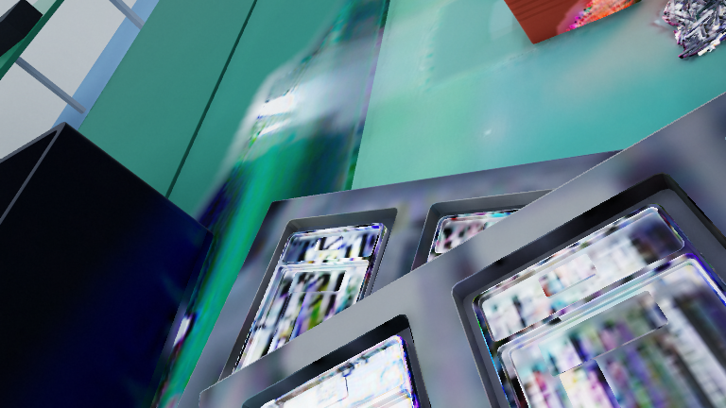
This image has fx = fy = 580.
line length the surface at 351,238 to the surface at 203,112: 62.6 centimetres
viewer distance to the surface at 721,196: 18.3 centimetres
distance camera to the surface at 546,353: 19.2 centimetres
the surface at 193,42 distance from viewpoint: 113.3 centimetres
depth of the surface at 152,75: 116.6 centimetres
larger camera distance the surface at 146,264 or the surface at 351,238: the surface at 146,264
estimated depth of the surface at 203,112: 88.7 centimetres
